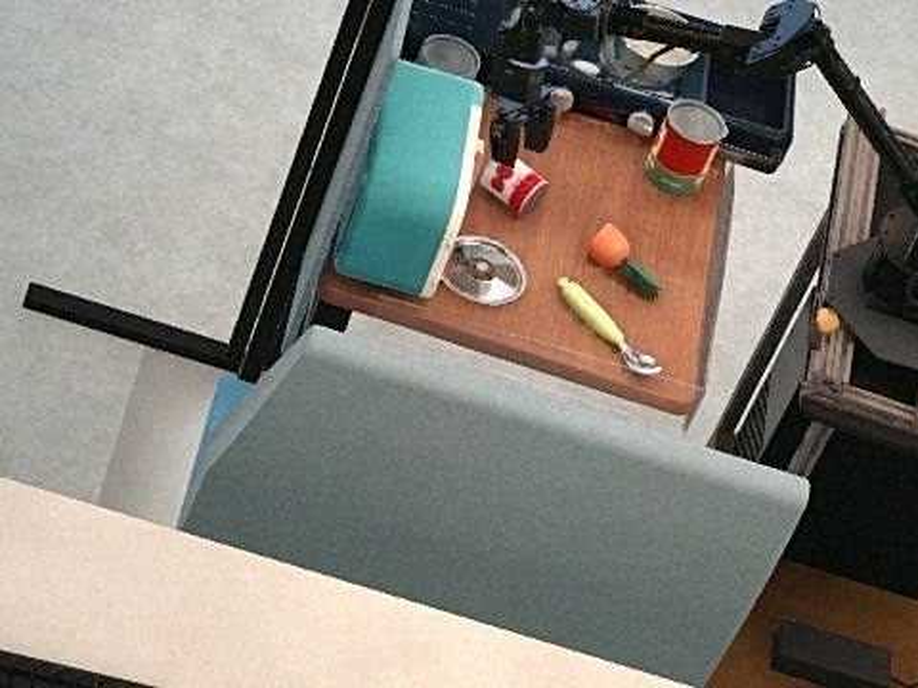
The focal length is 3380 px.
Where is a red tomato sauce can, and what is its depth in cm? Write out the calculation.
Pixel: (695, 136)
Edges: (663, 190), (706, 105)
Span in the image = sqrt((706 - 663)^2 + (190 - 105)^2) = 95 px
True span: about 10.4 cm
Depth = focal length * true span / span in the image = 3380 * 10.4 / 95 = 370.0 cm
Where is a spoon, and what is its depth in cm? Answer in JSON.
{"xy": [570, 289], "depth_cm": 348.9}
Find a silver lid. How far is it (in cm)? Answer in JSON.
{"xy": [484, 272], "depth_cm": 348.3}
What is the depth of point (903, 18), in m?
5.200
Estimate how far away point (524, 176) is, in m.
3.544
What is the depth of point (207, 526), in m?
3.414
